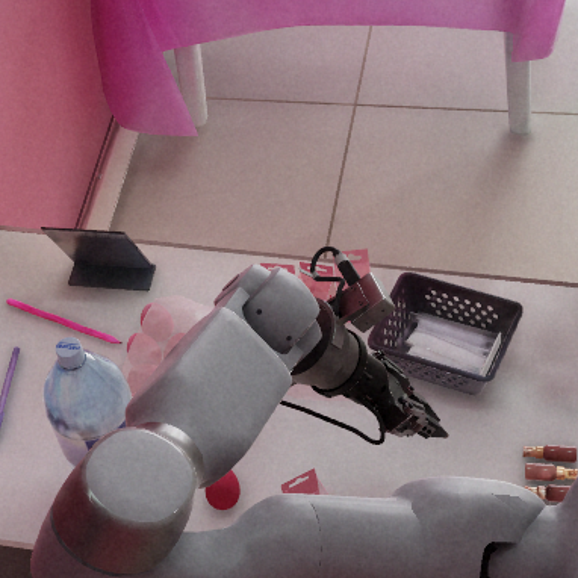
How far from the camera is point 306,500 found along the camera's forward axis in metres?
1.183

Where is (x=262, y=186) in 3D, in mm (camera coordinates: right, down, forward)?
(-54, -208, 3089)

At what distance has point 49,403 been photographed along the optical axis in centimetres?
156.2

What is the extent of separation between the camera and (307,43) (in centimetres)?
334.2

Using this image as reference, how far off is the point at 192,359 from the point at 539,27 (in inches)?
64.58

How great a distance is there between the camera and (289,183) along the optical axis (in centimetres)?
308.6

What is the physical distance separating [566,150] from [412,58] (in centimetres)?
42.6

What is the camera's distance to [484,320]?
6.014 ft

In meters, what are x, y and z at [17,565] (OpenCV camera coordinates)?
(-0.453, 0.461, 2.529)

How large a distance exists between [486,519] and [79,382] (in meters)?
0.496

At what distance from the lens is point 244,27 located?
2864 mm

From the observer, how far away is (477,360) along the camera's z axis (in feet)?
5.869

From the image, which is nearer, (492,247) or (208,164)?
(492,247)

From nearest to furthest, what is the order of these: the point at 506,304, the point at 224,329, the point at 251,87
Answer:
the point at 224,329
the point at 506,304
the point at 251,87

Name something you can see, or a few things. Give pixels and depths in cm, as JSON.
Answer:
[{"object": "black plastic basket", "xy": [406, 283], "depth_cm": 184.6}, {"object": "black stand", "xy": [103, 262], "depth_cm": 196.7}]

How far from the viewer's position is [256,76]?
329.4 cm

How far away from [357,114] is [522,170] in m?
0.380

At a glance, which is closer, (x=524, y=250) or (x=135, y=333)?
(x=135, y=333)
